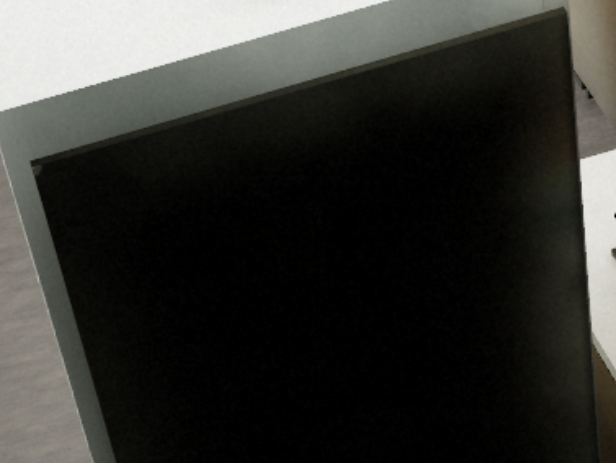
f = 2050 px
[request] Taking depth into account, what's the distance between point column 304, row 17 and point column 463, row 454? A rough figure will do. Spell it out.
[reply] eighty-three centimetres
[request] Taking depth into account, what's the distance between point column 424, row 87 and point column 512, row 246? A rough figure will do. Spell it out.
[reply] thirty-three centimetres
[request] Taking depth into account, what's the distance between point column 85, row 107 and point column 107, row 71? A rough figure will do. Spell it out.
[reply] five centimetres
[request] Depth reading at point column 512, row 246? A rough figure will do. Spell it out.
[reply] two hundred eighty-eight centimetres
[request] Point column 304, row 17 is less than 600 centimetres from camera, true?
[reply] yes
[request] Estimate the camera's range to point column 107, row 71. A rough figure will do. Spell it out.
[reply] two hundred fifty-six centimetres
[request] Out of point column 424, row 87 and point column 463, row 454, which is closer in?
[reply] point column 424, row 87
